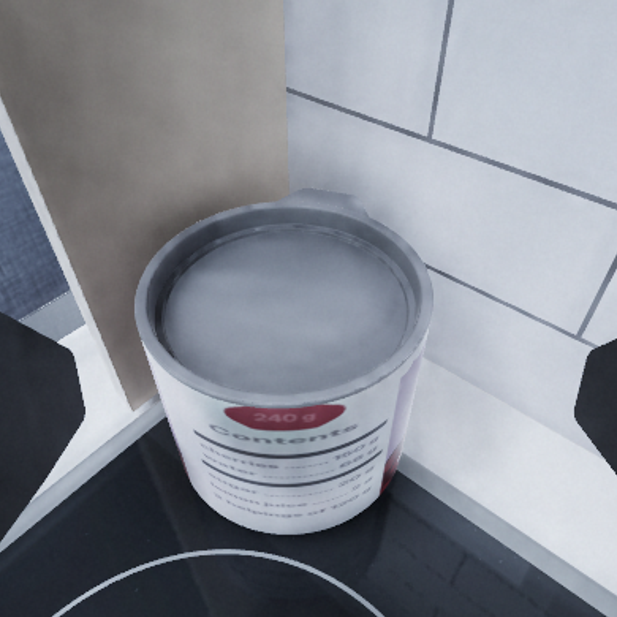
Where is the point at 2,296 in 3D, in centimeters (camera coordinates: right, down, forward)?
(-14.2, -0.6, 24.8)

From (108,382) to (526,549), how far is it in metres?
0.129

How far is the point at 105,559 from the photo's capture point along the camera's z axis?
128 millimetres

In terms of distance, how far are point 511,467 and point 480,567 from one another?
0.033m

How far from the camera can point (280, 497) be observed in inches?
4.61

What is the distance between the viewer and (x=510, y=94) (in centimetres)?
11.2

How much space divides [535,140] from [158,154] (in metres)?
0.085

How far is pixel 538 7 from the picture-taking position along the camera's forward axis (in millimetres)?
100

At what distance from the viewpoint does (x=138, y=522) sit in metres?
0.134

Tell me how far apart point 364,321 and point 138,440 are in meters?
0.078

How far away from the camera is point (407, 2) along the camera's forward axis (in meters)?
0.115

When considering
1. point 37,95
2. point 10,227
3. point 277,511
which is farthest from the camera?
point 10,227

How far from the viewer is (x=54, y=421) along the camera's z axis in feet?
0.235

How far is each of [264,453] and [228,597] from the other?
4.3cm

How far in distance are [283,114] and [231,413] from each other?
0.096m

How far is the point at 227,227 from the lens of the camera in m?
0.135

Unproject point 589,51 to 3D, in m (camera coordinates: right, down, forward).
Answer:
(0.052, -0.048, 0.098)

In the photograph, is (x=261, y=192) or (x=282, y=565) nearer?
(x=282, y=565)

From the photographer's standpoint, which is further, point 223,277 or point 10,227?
point 10,227

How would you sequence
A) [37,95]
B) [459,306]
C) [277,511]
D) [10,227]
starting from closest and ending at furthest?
[37,95], [277,511], [459,306], [10,227]

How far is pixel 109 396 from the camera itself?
0.167 meters

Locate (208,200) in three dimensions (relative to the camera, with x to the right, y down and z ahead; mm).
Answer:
(-28, -30, 147)
